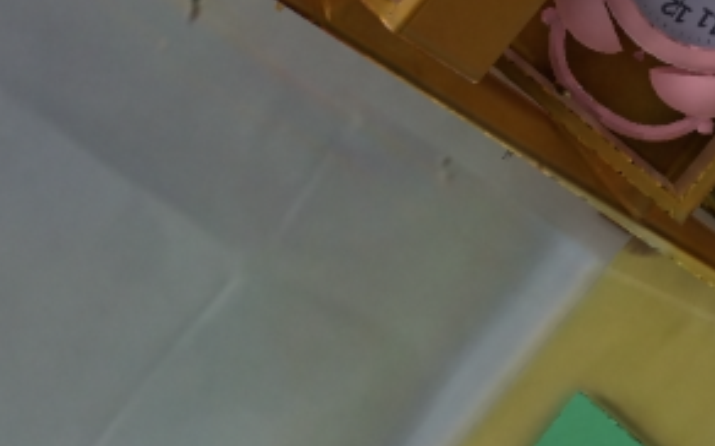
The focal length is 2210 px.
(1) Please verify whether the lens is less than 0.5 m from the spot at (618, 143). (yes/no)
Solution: No.
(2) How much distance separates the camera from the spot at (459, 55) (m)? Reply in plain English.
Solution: In camera coordinates, the spot at (459, 55) has a depth of 0.709 m.
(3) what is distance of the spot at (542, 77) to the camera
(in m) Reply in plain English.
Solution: The distance from the camera to the spot at (542, 77) comes out to 0.863 m.
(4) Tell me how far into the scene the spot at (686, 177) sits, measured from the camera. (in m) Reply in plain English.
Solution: The distance between the lens and the spot at (686, 177) is 0.855 m.
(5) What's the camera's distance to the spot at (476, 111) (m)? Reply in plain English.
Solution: By my estimate, the spot at (476, 111) is 0.799 m from the camera.
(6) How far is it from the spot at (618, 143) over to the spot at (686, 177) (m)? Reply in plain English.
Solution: The distance separating the spot at (618, 143) and the spot at (686, 177) is roughly 0.031 m.
